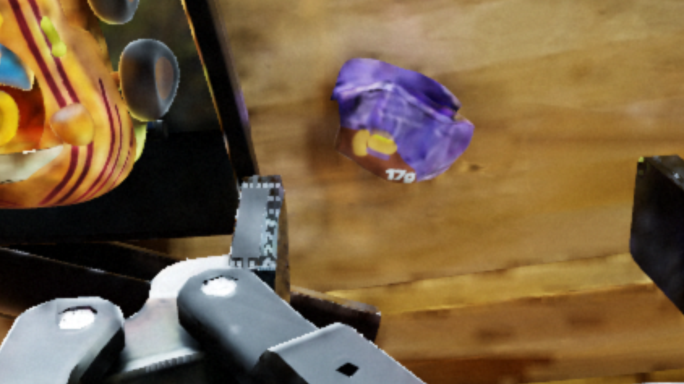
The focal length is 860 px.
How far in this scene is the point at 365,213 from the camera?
40.3 centimetres

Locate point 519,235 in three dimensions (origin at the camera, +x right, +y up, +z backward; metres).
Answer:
(0.084, -0.020, -0.414)

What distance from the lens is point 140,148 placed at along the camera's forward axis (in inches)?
12.56

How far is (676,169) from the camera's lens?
154 mm

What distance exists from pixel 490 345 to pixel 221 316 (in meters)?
0.356

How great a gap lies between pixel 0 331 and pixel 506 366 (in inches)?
10.49

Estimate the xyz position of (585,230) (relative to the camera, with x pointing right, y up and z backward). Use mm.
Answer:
(114, -18, -410)

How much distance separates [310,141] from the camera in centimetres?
36.9

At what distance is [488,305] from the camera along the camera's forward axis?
1.382ft

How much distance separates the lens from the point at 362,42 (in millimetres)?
328

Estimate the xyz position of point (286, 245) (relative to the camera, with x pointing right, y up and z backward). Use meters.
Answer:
(-0.010, -0.009, -0.146)

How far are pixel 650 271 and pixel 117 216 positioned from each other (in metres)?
0.226

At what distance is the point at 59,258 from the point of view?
41.1 centimetres

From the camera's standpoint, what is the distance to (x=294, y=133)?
0.365m

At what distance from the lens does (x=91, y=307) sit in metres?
0.113

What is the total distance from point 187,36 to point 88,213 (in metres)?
0.081
